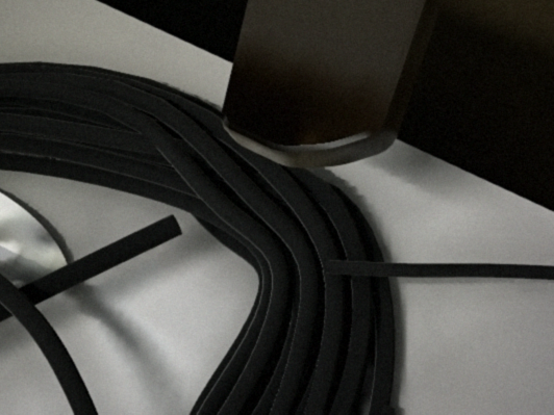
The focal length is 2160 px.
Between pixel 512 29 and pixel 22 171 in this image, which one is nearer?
pixel 22 171

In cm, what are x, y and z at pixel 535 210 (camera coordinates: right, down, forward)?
(7.0, 0.1, 58.8)

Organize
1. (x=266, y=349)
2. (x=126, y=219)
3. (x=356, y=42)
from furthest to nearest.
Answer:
(x=126, y=219)
(x=266, y=349)
(x=356, y=42)

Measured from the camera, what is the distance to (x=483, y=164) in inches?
55.21

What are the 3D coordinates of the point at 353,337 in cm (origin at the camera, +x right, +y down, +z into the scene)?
(2.0, 3.5, 57.7)

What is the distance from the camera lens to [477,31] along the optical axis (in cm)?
143.9

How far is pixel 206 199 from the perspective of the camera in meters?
0.60

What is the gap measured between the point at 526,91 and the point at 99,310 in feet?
2.71

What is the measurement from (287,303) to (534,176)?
2.691ft

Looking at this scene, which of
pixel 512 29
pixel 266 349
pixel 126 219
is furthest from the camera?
pixel 512 29

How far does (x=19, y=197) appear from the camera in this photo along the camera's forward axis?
2.110 ft

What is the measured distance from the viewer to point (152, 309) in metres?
0.61

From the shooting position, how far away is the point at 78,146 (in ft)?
2.05

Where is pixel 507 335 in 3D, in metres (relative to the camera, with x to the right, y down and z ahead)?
(0.062, 0.034, 0.577)

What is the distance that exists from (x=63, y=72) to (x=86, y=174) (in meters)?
0.03

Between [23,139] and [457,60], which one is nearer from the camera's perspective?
[23,139]

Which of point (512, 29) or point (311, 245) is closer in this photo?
point (311, 245)

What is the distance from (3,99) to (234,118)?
117mm

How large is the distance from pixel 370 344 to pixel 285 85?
0.267 ft

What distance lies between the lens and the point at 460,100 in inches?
56.09

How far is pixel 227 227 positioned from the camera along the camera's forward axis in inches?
23.62

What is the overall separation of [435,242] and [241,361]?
0.06 m

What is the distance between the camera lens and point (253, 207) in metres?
0.59
